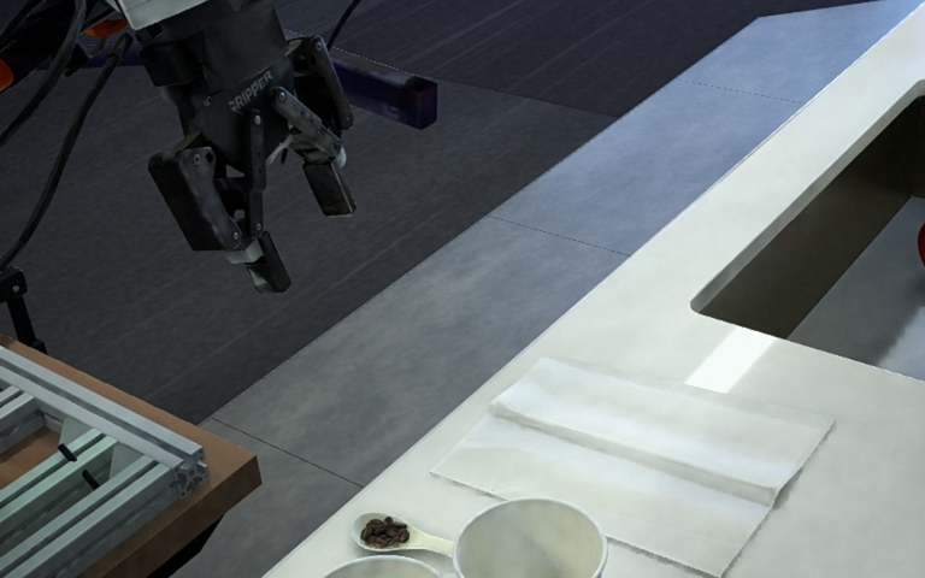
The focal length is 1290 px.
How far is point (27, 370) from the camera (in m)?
1.303
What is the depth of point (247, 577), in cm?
213.0
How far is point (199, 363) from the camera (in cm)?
269.2
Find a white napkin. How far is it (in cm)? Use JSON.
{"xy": [710, 448], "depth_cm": 96.8}
